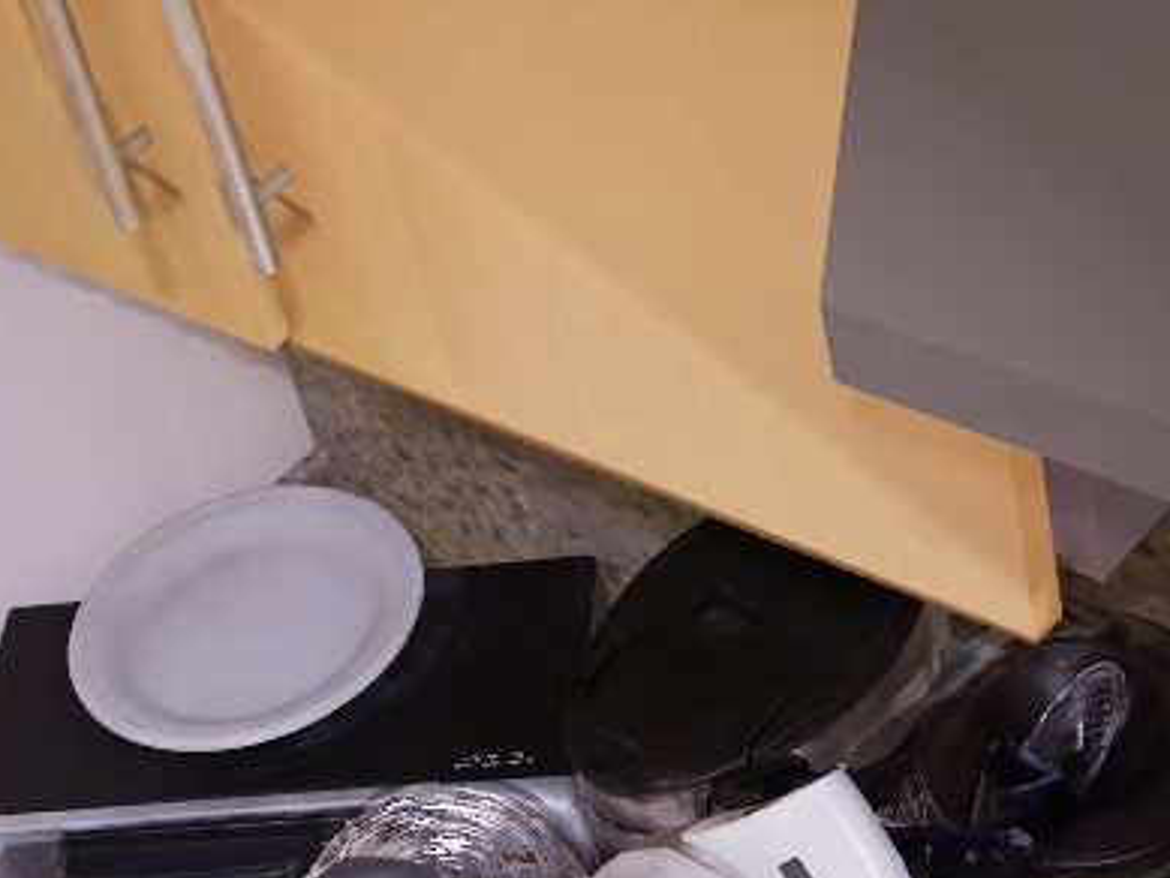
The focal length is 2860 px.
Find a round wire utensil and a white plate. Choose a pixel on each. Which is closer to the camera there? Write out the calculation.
Round wire utensil: pixel (560, 837), depth ≈ 145.9 cm
White plate: pixel (299, 623), depth ≈ 172.5 cm
Comparison: 145.9 < 172.5
Closer to the camera: round wire utensil
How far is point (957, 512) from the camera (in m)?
1.041
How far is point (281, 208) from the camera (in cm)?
123.7
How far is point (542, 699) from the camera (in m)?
1.634
